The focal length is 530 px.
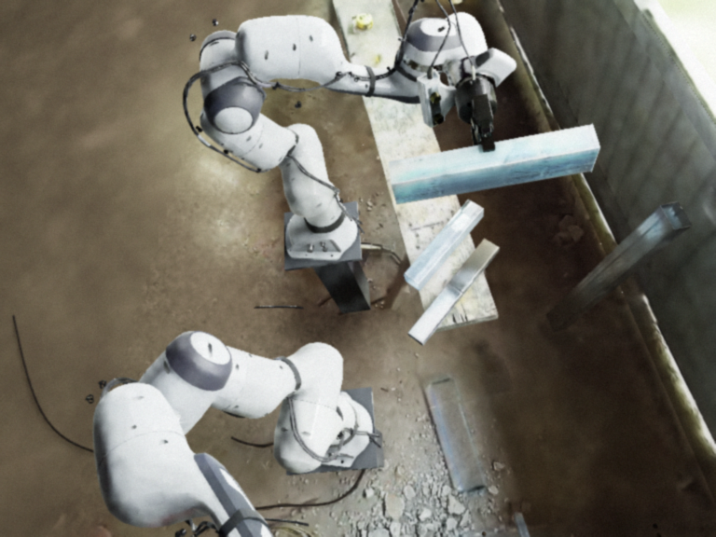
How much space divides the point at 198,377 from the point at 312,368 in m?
0.313

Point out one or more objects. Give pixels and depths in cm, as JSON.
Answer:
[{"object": "silver tube", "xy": [429, 328], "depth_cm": 142.1}, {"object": "grey post", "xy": [572, 306], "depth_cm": 172.1}, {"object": "concrete rubble", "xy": [397, 503], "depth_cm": 176.1}]

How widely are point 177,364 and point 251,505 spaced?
0.240 metres

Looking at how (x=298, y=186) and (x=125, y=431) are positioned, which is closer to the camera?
(x=125, y=431)

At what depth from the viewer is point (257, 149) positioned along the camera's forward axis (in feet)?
3.781

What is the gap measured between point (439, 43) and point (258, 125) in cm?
40.4

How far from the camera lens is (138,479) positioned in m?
0.611

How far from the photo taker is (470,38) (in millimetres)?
1044

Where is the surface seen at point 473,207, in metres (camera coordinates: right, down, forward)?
(0.327, -0.174, 1.517)

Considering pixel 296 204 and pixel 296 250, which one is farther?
pixel 296 250

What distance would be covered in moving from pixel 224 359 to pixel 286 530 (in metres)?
1.256

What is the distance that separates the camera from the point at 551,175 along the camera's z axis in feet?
3.188

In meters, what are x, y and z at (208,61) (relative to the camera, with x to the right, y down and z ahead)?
(-0.282, -0.391, 1.007)

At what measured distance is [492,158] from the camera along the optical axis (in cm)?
93.6

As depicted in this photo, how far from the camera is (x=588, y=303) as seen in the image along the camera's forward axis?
164.3cm

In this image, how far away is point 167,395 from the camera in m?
0.764

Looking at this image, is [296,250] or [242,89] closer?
[242,89]

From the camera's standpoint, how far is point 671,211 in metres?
1.301
